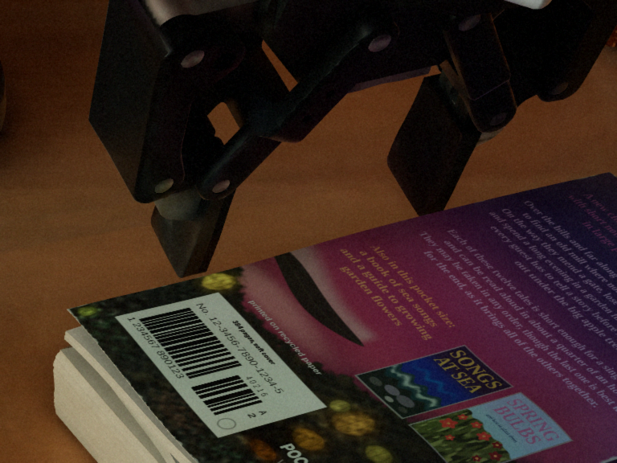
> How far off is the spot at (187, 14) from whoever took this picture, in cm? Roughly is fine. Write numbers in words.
Fifty-four centimetres.
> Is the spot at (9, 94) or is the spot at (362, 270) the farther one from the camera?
The spot at (9, 94).
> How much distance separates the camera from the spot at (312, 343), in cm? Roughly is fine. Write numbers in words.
Fifty-eight centimetres.
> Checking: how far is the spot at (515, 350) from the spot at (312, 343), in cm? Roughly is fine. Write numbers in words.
Five centimetres.
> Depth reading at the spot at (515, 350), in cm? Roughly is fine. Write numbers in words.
Fifty-eight centimetres.
